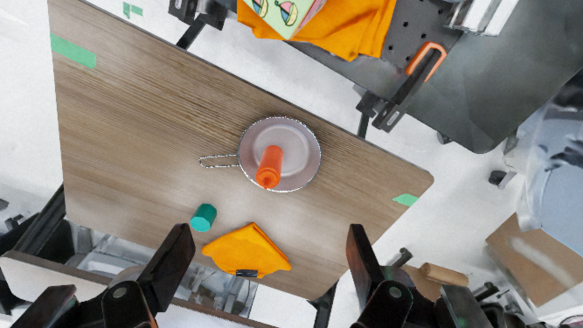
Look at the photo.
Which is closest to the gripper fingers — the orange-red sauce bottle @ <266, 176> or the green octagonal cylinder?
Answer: the orange-red sauce bottle
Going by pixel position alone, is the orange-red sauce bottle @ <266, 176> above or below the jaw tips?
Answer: above
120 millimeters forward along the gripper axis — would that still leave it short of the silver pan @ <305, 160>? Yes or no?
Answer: yes
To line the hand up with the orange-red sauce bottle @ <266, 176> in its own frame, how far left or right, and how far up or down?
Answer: 23 millimeters to the left; 55 millimeters down
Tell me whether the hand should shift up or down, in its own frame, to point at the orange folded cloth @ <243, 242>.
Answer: down
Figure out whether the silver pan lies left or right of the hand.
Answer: right
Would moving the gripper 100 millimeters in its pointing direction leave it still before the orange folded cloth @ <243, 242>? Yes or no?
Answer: yes
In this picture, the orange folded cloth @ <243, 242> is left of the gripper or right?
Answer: left
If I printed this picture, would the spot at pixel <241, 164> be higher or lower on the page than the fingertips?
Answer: higher
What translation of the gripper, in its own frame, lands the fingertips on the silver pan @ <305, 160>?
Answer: 35 millimeters to the right; 71 millimeters down; 260 millimeters forward
